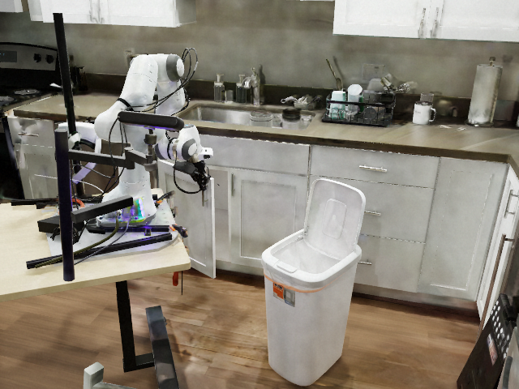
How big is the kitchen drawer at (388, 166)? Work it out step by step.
Actual size ≈ 59.6 cm
Edges: (310, 158), (437, 172)
Size in pixels = √((437 − 310)² + (172 − 158)²) = 128 px
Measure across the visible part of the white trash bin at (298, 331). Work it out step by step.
Actual size ≈ 36.2 cm
Edges: (266, 327), (346, 323)
Size in pixels = √((346 − 266)² + (327 − 323)²) = 80 px
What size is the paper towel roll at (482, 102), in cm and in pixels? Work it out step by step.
Actual size ≈ 29.0 cm
Edges: (478, 123), (490, 66)
Size in pixels = √((490 − 478)² + (123 − 66)²) = 58 px
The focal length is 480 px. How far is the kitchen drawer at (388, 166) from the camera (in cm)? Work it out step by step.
Distance from the camera = focal length × actual size ÷ size in pixels = 480 × 59.6 ÷ 128 = 223.5 cm
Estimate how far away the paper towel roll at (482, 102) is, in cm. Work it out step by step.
Distance from the camera = focal length × actual size ÷ size in pixels = 480 × 29.0 ÷ 58 = 240.0 cm
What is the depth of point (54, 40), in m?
3.224
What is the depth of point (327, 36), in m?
2.729
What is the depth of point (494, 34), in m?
2.199
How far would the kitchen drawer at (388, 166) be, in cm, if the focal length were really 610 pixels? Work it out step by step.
Distance from the camera = focal length × actual size ÷ size in pixels = 610 × 59.6 ÷ 128 = 284.0 cm
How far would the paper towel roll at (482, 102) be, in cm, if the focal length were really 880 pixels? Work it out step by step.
Distance from the camera = focal length × actual size ÷ size in pixels = 880 × 29.0 ÷ 58 = 440.0 cm
